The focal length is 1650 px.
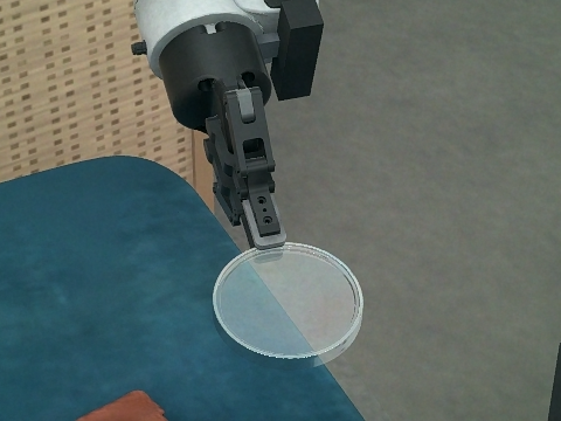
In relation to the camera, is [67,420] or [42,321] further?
[42,321]

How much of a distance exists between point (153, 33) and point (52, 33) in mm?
727

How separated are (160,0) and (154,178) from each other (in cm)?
24.7

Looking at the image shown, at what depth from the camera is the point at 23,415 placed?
3.921 ft

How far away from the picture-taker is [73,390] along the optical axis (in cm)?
121.5

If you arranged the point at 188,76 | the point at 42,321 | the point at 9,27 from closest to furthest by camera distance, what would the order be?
the point at 188,76 < the point at 42,321 < the point at 9,27

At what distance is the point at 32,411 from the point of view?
1.199m

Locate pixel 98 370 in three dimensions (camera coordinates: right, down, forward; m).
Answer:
(-0.136, 0.119, 1.231)

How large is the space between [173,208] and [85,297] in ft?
0.414

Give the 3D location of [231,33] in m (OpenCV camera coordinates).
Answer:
(-0.035, -0.127, 1.183)

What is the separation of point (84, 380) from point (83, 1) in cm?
77.2

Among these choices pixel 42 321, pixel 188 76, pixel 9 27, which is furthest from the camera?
pixel 9 27

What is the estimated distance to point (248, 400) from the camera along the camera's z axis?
120.8 centimetres

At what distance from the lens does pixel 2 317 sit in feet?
4.182

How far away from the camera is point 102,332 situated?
126.2cm

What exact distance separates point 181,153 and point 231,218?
37.19 inches

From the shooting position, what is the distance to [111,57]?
1.966 meters

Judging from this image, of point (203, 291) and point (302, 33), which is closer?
point (302, 33)

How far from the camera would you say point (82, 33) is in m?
1.921

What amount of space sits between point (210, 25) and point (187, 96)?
58 mm

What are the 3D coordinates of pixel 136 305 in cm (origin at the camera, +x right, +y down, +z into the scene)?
(-11.3, 7.4, 128.5)

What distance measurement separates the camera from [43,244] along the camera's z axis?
4.398 ft

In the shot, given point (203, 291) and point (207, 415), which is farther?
point (203, 291)
